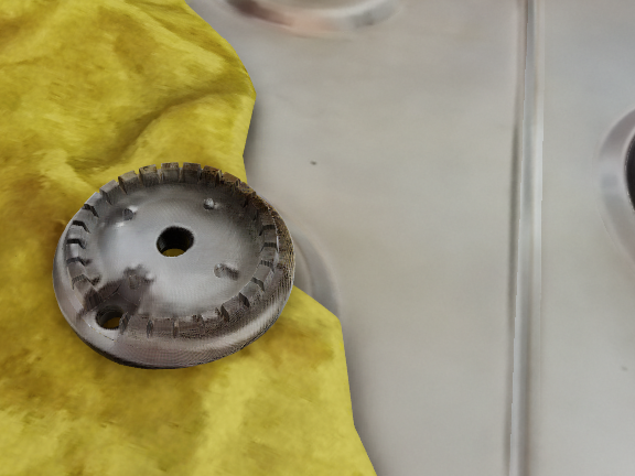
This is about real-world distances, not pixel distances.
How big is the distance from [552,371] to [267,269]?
10.2 cm

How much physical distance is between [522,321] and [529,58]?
6.13 inches

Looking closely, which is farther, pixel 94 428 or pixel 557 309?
pixel 557 309

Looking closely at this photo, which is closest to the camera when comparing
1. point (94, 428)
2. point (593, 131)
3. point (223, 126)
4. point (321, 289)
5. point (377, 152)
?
point (94, 428)

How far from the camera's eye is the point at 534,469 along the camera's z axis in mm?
224

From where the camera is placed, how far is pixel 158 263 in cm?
21.6

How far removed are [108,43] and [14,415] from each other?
0.153 meters

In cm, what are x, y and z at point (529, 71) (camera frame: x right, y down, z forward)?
(9.7, -7.7, 35.6)

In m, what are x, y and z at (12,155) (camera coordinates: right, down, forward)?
(-0.104, -0.028, 0.257)

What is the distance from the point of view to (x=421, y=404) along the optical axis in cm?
23.3

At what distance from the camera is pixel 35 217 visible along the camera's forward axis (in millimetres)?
234

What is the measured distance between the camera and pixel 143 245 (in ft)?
0.722

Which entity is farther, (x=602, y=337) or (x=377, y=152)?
(x=377, y=152)

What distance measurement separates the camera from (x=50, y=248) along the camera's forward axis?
0.229m

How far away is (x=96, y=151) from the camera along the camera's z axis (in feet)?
0.876

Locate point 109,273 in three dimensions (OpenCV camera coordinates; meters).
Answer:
(-0.059, 0.010, 0.216)

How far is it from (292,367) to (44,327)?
2.87 inches

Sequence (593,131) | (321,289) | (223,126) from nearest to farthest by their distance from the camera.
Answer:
1. (321,289)
2. (223,126)
3. (593,131)

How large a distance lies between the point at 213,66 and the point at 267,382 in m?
0.144

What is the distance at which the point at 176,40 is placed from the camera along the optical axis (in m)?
0.304

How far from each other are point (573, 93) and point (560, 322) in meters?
0.134

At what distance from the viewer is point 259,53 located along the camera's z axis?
335mm

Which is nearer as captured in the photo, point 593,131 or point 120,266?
point 120,266
